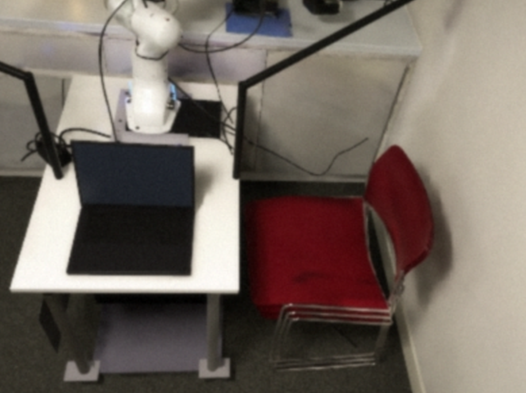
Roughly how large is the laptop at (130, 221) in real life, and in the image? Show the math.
Real size ≈ 36.8 cm
Endpoints: (129, 275), (133, 143)
Size in pixels = √((133 - 129)² + (275 - 143)²) = 132 px
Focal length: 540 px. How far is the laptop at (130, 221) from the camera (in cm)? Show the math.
Depth = focal length × real size / size in pixels = 540 × 36.8 / 132 = 150.5 cm
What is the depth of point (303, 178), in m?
2.84
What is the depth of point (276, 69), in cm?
150.5
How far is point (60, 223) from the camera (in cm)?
157.6
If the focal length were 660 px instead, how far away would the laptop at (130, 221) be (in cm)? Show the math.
Depth = focal length × real size / size in pixels = 660 × 36.8 / 132 = 184.0 cm
